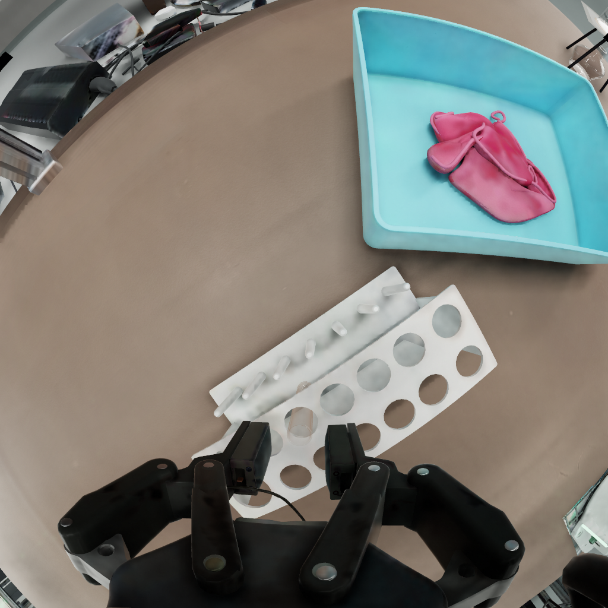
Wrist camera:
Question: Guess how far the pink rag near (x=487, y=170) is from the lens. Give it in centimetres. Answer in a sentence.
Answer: From the viewpoint of this photo, the pink rag near (x=487, y=170) is 24.8 centimeters away.

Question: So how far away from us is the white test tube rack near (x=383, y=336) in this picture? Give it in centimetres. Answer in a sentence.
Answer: The white test tube rack near (x=383, y=336) lies at roughly 18.1 centimeters from the camera.

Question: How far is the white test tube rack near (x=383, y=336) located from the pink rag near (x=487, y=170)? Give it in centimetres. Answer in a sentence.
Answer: Taking depth into account, the white test tube rack near (x=383, y=336) and the pink rag near (x=487, y=170) are 22.5 centimeters apart.

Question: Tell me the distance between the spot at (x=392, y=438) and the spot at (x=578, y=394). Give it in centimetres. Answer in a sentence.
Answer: Measured in 3D, the distance from the spot at (x=392, y=438) to the spot at (x=578, y=394) is 32.0 centimeters.

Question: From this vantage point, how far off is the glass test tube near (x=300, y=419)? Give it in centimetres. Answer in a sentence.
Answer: The estimated depth of the glass test tube near (x=300, y=419) from the camera is 16.9 centimeters.

